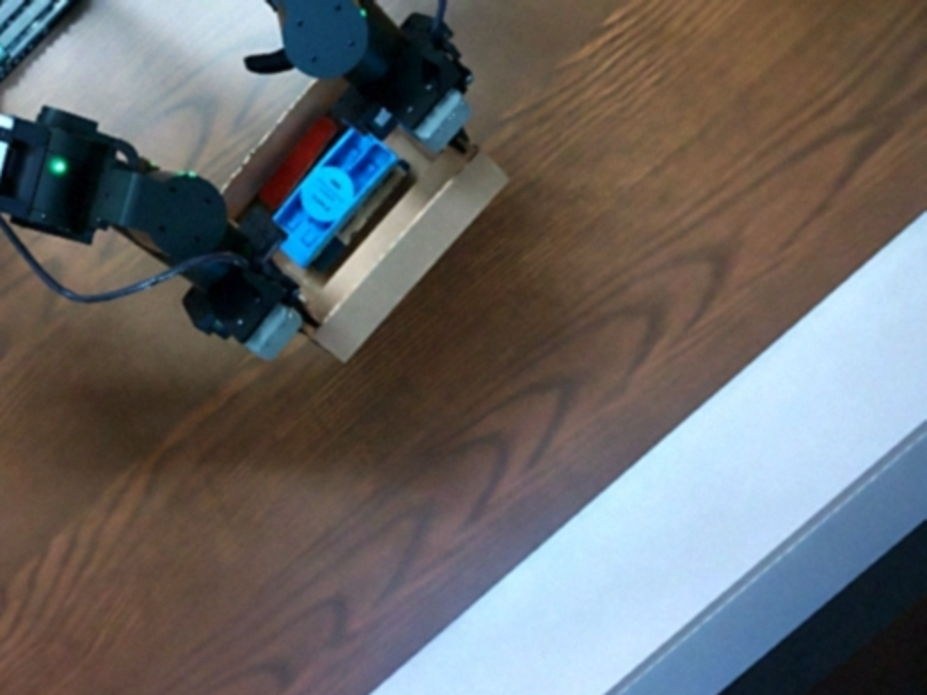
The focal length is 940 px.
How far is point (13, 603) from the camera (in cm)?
102.2
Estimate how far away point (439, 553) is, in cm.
98.0
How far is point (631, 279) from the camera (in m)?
0.95
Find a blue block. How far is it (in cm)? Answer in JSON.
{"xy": [311, 199], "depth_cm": 91.1}
